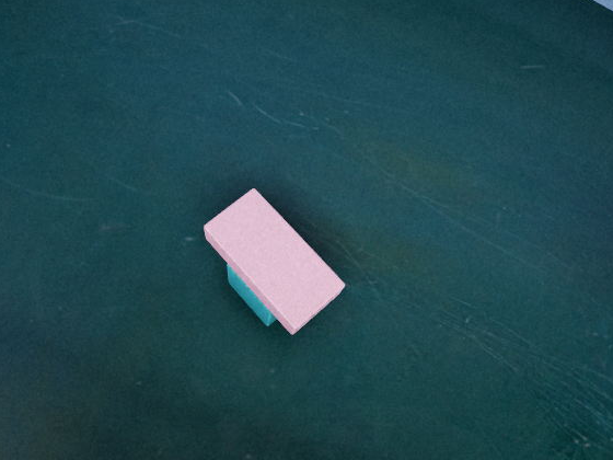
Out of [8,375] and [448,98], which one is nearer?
[8,375]

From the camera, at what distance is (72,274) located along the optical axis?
0.230 m

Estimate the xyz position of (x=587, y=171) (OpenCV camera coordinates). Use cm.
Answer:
(19.2, -4.2, 29.8)

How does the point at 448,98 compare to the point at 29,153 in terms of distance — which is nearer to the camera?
the point at 29,153

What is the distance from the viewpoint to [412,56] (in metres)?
0.313

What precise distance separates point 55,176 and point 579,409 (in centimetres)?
32.3

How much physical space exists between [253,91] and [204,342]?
15.0cm

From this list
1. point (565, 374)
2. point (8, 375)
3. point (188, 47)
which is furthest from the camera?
point (188, 47)

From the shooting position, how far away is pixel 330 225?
0.846 feet

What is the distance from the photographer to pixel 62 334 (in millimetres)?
218

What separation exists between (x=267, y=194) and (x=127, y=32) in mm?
153

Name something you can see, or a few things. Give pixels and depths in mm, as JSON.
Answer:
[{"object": "pink block", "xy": [270, 239], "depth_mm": 204}]

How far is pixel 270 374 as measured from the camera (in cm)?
22.5

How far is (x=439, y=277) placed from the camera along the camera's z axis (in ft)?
0.835

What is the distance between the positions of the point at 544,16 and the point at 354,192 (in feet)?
0.834

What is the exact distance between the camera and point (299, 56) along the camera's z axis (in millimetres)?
300

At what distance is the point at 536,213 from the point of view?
0.279 meters

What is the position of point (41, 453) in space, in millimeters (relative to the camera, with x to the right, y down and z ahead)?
(-126, 107, 194)
